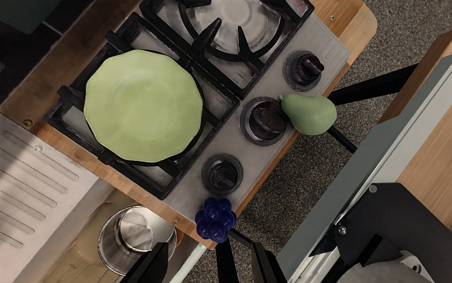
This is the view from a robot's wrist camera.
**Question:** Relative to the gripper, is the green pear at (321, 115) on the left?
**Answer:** No

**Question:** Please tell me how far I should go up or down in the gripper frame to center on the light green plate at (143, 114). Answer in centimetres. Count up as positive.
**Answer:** 11.1

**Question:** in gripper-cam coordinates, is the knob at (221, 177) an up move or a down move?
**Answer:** up

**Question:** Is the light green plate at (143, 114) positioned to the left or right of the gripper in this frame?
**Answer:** left

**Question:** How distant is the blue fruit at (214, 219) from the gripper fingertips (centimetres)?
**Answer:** 3.6

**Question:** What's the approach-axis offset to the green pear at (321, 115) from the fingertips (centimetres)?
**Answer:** 2.6

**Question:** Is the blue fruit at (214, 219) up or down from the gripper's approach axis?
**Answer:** up

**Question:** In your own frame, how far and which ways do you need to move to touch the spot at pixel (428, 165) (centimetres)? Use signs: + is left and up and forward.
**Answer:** (-33.2, 5.3, 12.1)

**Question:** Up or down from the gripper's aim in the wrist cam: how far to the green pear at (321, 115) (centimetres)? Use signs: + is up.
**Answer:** 11.1

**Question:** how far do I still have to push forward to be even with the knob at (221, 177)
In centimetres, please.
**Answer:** 3.9

